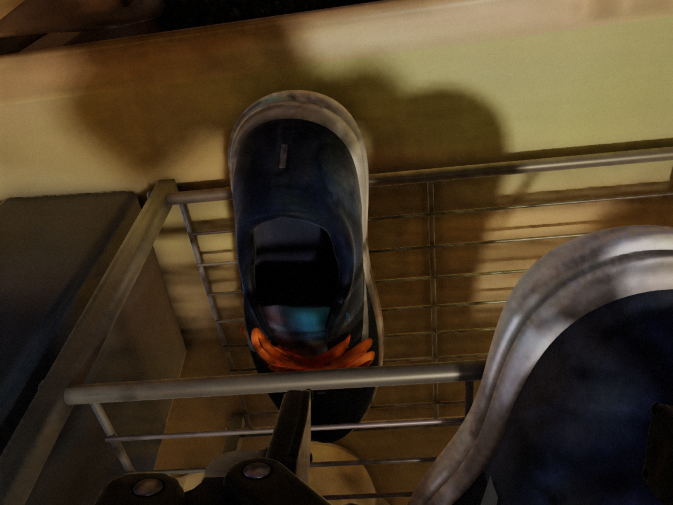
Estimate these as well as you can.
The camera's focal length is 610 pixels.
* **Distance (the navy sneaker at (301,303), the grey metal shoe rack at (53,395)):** 22.0 cm
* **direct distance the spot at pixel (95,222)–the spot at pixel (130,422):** 15.1 cm
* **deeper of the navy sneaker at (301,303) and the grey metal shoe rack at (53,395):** The navy sneaker
